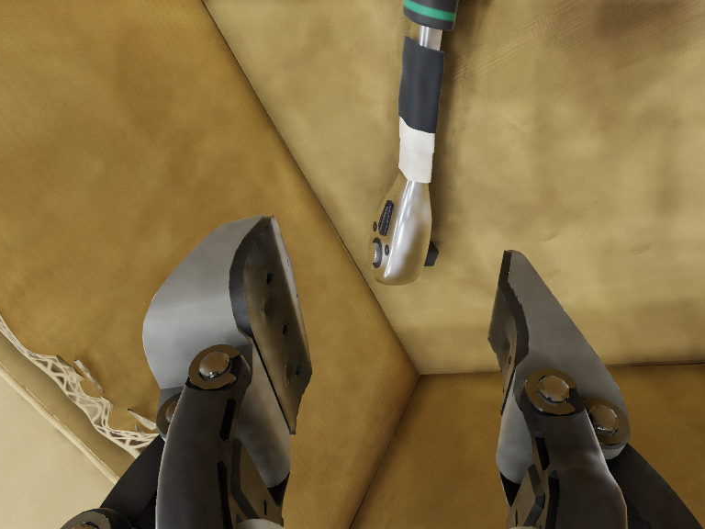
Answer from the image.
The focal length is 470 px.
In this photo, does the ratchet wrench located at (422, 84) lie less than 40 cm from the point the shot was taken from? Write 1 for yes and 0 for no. 1
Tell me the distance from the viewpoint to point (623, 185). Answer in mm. 178 mm.
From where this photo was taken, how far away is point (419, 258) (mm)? 214 mm.
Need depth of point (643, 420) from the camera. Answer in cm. 19.8 cm.
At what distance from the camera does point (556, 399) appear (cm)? 7.6 cm.
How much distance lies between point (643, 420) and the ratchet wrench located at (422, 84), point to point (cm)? 17.0 cm.
